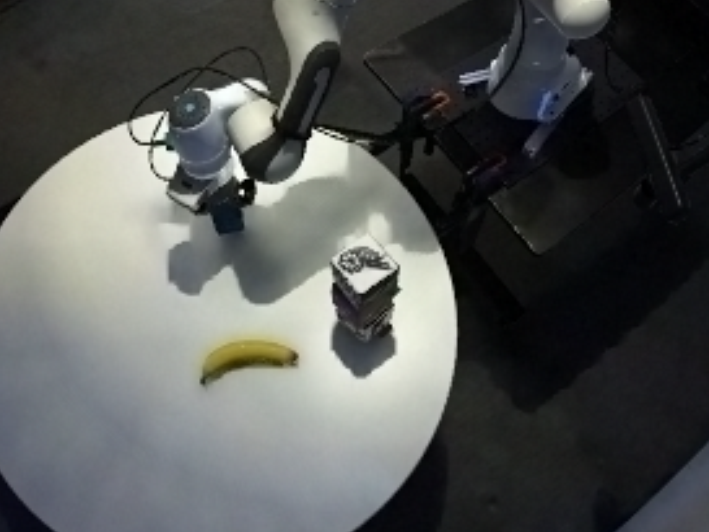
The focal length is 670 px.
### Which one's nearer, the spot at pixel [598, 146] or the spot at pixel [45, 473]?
The spot at pixel [45, 473].

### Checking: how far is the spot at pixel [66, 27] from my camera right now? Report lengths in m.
Around 2.52 m.

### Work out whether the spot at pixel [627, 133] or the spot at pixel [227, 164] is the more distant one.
The spot at pixel [627, 133].

